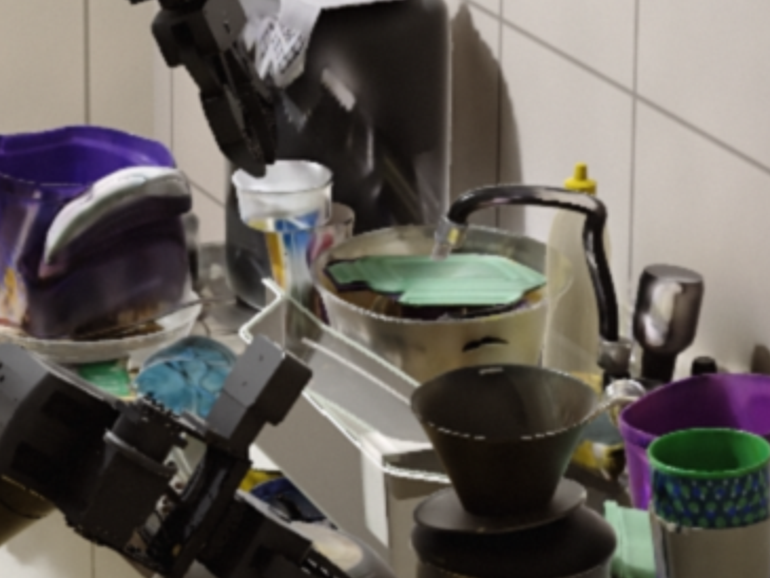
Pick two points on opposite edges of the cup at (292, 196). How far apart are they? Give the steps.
Physical size ≈ 8.3 cm
Opposite edges: (238, 196), (331, 196)
Size in pixels = 331 − 238 = 93 px
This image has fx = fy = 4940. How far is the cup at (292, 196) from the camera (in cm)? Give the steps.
Distance from the camera = focal length × physical size ÷ size in pixels = 4940 × 8.3 ÷ 93 = 440.9 cm
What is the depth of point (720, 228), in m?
4.225
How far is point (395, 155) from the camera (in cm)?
453.2
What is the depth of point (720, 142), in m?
4.205
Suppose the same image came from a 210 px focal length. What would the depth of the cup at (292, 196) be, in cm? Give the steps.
Distance from the camera = focal length × physical size ÷ size in pixels = 210 × 8.3 ÷ 93 = 18.7 cm
